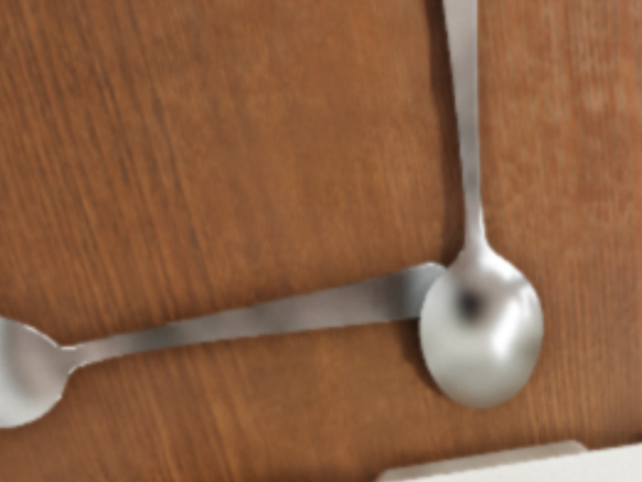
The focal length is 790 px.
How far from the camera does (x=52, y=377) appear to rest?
10.77 inches

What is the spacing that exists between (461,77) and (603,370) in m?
0.116

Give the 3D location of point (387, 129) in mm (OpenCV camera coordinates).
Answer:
(22, -35, 252)

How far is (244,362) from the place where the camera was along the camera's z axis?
284 millimetres

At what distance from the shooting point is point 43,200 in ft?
0.905

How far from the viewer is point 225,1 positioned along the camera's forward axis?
0.815ft

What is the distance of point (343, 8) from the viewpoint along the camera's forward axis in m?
0.244

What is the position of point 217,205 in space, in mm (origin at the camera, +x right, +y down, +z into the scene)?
(-32, -11, 268)

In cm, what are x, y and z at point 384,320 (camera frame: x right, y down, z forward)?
(2.2, 2.7, 26.6)

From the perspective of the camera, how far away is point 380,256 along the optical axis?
266 millimetres

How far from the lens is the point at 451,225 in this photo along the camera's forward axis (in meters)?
0.259

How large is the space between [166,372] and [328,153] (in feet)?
0.319

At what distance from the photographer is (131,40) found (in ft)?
0.840

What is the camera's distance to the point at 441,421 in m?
0.281
